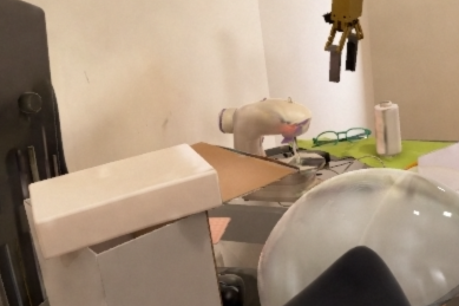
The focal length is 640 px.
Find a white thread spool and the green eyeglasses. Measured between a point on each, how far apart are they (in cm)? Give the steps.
White thread spool: at (391, 141), depth: about 136.3 cm
Green eyeglasses: at (332, 136), depth: about 148.9 cm
Gap in the image plane: about 12.1 cm
Depth gap = 148.9 - 136.3 = 12.6 cm
Total distance = sqrt(gap in the image plane^2 + depth gap^2) = sqrt(12.1^2 + 12.6^2) = 17.5 cm
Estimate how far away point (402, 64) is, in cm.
313.7
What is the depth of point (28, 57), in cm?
99.4
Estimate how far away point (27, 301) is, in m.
0.991
